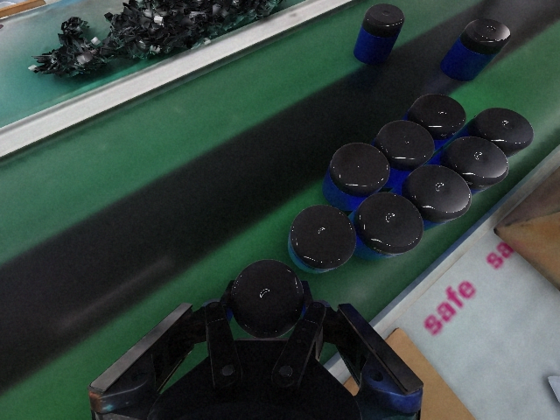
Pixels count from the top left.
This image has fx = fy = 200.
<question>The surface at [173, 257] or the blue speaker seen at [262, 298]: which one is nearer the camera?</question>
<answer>The blue speaker seen at [262, 298]</answer>
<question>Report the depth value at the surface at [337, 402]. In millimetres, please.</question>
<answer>79 mm</answer>
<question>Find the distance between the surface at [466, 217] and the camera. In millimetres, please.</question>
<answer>235 mm</answer>
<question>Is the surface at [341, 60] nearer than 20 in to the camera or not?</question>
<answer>Yes</answer>
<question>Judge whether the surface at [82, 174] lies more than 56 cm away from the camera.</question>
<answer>No</answer>
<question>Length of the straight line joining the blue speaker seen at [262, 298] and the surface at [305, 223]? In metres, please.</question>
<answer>0.070 m</answer>
